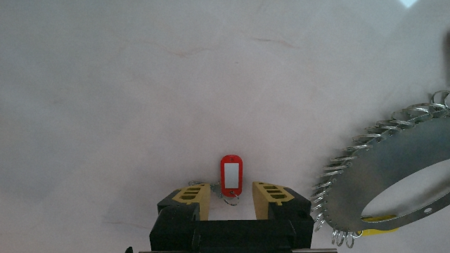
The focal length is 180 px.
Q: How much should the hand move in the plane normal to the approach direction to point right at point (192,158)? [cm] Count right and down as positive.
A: [-3.8, -2.6]
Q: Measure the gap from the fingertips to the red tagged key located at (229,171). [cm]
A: 1.6
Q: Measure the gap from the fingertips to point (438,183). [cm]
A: 21.6
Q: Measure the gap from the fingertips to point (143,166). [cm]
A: 9.1
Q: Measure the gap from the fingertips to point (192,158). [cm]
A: 4.8
